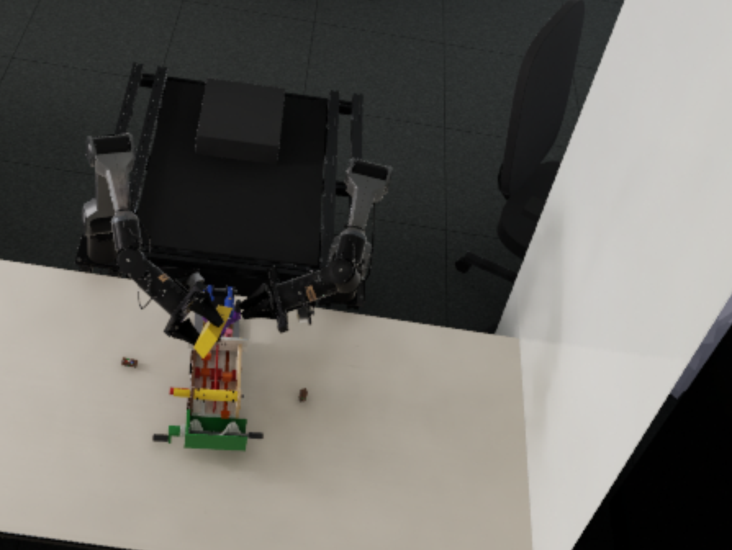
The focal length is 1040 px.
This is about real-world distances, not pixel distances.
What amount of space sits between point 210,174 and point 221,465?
909 mm

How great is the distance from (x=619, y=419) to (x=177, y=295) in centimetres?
90.4

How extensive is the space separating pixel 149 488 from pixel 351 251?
25.65 inches

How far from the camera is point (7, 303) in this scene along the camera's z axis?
241.4 centimetres

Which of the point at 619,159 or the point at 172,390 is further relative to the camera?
the point at 172,390

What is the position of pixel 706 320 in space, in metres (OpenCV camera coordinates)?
(0.485, 0.064, 1.502)

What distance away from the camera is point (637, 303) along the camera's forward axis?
5.894 feet

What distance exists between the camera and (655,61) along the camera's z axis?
73.67 inches

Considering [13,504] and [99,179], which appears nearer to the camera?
[13,504]

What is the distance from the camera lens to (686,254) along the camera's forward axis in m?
1.61

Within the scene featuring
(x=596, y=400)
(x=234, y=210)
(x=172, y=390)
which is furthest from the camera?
(x=234, y=210)

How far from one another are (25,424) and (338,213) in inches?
73.13

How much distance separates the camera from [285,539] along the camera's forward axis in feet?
7.06

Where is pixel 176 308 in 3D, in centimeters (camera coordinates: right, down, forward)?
(-39.0, 6.9, 211.8)

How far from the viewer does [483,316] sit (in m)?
3.66

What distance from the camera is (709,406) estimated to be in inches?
104.14

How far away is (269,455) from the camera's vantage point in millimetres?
2274

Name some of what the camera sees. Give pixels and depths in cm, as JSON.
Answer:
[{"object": "trough", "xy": [190, 439], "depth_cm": 217.1}]
